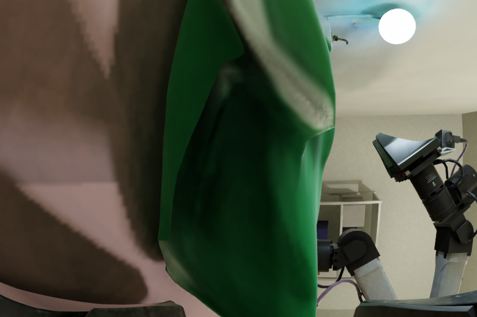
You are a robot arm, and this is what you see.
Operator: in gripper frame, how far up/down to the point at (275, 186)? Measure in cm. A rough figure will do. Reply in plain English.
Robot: The TCP, moving up or down in the tool frame to center on the point at (275, 186), needs to go 5 centimeters up.
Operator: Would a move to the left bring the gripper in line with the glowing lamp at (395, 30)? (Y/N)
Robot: N.
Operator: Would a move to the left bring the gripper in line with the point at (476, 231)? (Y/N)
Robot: N.
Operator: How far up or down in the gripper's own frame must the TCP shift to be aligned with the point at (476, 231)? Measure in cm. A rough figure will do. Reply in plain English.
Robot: For the arm to point straight at the point at (476, 231), its up/down shift in the tool frame is 13 centimeters down.
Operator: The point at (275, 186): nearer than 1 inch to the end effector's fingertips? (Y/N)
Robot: N.
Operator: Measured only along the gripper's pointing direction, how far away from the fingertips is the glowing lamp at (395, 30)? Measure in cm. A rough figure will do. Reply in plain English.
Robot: The forward distance from the fingertips along the approach axis to the glowing lamp at (395, 30) is 30 centimeters.
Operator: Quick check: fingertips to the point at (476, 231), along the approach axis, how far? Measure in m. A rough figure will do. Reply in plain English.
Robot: Ignoring sideways offset, the point at (476, 231) is ahead of the fingertips along the approach axis by 0.19 meters.
